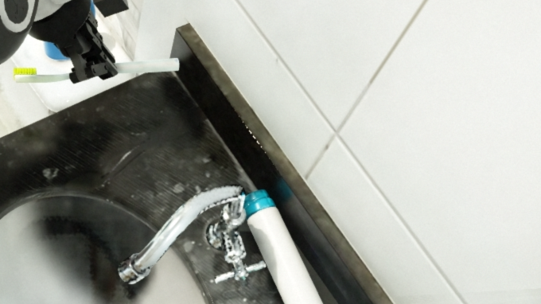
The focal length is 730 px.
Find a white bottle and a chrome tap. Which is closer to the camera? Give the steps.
White bottle: pixel (290, 266), depth: about 83.2 cm
Chrome tap: pixel (139, 266), depth: about 61.6 cm
Depths: 61.6 < 83.2
Answer: chrome tap
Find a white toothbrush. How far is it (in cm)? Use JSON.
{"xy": [135, 68], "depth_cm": 85.4}
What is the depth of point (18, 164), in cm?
83.9
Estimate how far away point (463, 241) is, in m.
0.67
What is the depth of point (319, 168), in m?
0.81
